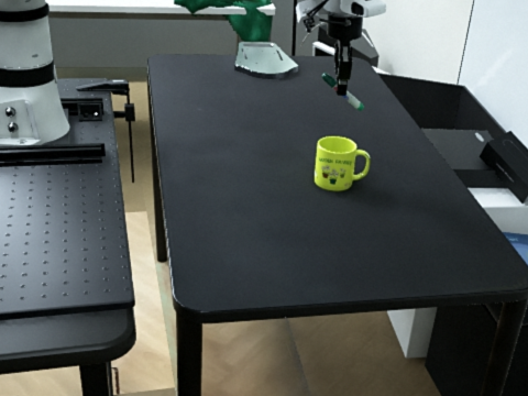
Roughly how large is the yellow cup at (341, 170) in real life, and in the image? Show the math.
Real size: about 12.3 cm
Edges: (340, 191), (345, 137)
Apparent size = sqrt((345 - 340)^2 + (191 - 137)^2) = 54 px
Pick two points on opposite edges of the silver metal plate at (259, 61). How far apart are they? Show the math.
Real size: about 17.9 cm
Edges: (235, 60), (293, 60)
Apparent size = 293 - 235 = 58 px
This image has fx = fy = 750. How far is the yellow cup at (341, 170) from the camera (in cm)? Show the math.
Depth = focal length * real size / apparent size = 750 * 12.3 / 54 = 170.8 cm
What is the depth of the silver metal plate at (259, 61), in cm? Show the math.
Depth = focal length * real size / apparent size = 750 * 17.9 / 58 = 231.5 cm
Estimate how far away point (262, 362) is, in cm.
226.4
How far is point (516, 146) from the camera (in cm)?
212.3
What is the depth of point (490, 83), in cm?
252.2
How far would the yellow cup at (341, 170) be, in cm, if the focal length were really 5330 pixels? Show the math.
Depth = focal length * real size / apparent size = 5330 * 12.3 / 54 = 1214.1 cm
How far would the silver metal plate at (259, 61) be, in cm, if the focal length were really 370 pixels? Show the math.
Depth = focal length * real size / apparent size = 370 * 17.9 / 58 = 114.2 cm
